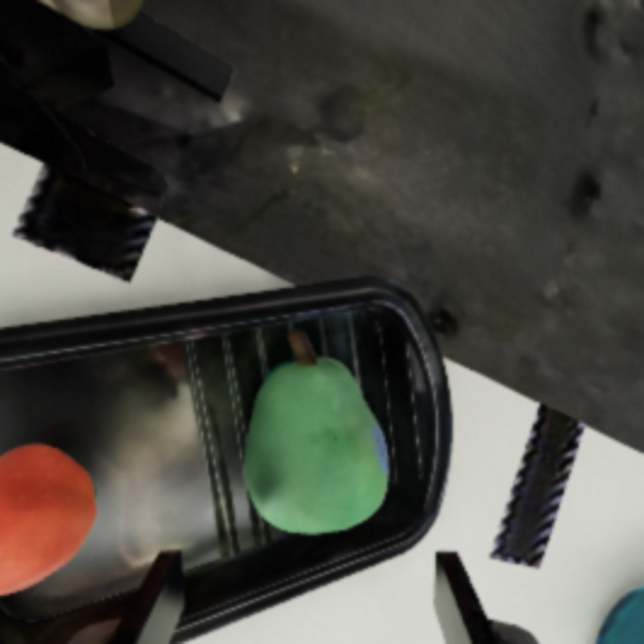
The surface at <538, 611> vs the green pear plush located at <318, 434>, closer to tool tip?
Options: the green pear plush located at <318, 434> | the surface at <538, 611>
the green pear plush located at <318, 434>
Give the horizontal offset in the image from the fingertips to the surface at <240, 608>.
Options: left: 3.4 cm | right: 3.4 cm
left: 3.4 cm
Is the gripper going to be short of the surface at <240, 608> even after moving 9 cm in the direction it points?
Options: No | Yes
No
vertical distance from gripper axis to the surface at <240, 608> (end-effector frame)?
Options: up: 5.7 cm | down: 5.7 cm
down: 5.7 cm
